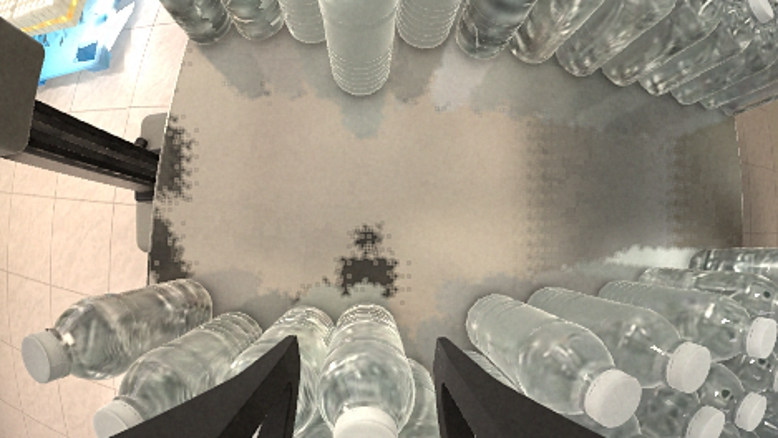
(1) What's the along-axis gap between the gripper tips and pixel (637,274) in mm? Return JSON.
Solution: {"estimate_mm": 212}
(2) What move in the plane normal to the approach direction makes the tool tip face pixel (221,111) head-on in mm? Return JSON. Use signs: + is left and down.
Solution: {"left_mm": 158, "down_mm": -53}
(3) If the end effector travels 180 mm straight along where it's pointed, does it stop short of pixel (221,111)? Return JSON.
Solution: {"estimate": true}
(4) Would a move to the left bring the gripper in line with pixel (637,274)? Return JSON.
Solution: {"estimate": false}
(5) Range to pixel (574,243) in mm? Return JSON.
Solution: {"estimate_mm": 355}
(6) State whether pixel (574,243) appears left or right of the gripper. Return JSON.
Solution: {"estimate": "right"}
